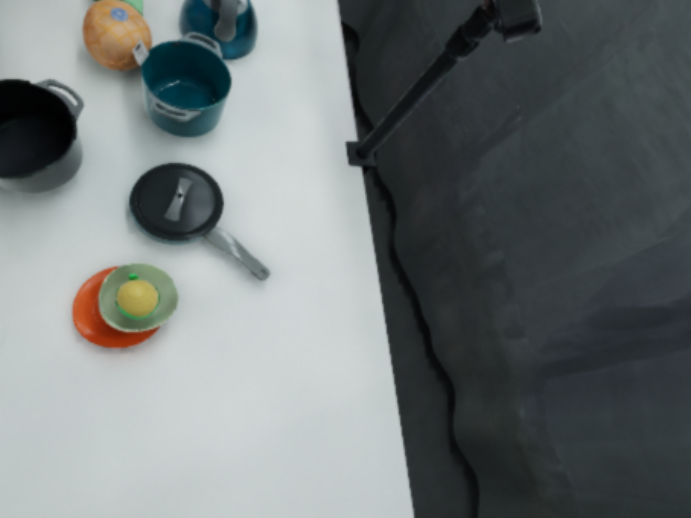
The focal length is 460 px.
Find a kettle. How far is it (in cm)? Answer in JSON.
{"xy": [236, 29], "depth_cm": 73.0}
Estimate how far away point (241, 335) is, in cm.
61.0
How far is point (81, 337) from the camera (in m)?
0.539
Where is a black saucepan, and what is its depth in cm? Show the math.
Location: (19, 154)
Edges: (36, 82), (36, 193)
Size in the image = 193 - 82 = 111 px
True size ~ 12.9 cm
Depth = focal length * true size / size in the image = 460 * 12.9 / 111 = 53.5 cm
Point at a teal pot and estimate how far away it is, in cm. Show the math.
Location: (172, 89)
Edges: (186, 33), (186, 137)
Size in the image = 137 - 33 = 104 px
True size ~ 14.4 cm
Depth = focal length * true size / size in the image = 460 * 14.4 / 104 = 63.7 cm
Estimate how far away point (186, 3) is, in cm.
71.9
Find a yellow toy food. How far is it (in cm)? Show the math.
Location: (140, 296)
Edges: (121, 285), (153, 313)
Size in the image = sqrt((153 - 121)**2 + (313 - 285)**2) = 43 px
True size ~ 5.0 cm
Depth = focal length * true size / size in the image = 460 * 5.0 / 43 = 53.5 cm
